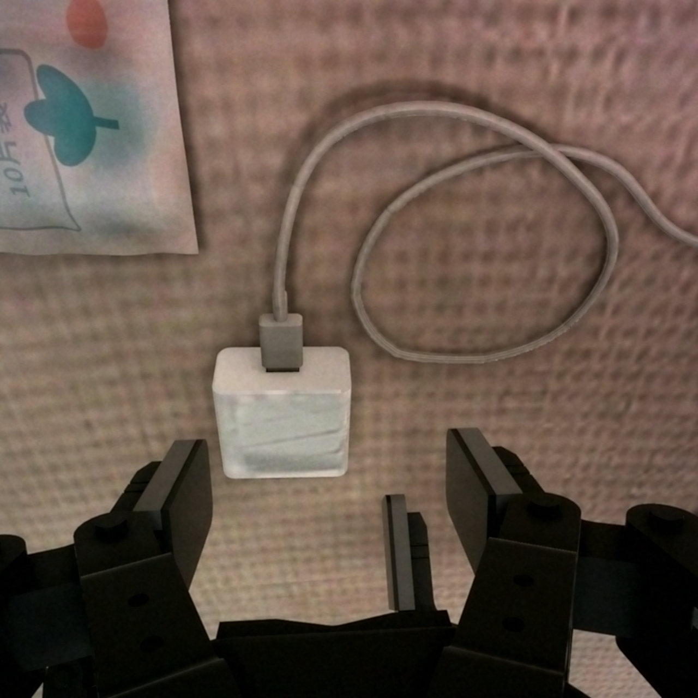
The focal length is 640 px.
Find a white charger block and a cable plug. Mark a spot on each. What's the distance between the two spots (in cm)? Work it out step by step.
White charger block: at (284, 428), depth ≈ 24.8 cm
Cable plug: at (274, 355), depth ≈ 23.8 cm
Difference in the image plane ≈ 2.9 cm
Depth difference = 24.8 - 23.8 = 1.0 cm
Distance = √(difference in the image plane² + depth difference²) = √(2.9² + 1.0²) = 3.1 cm
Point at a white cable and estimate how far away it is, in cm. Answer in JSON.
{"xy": [354, 123], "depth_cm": 19.1}
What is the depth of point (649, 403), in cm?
28.9
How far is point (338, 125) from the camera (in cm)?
19.2
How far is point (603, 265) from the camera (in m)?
0.24
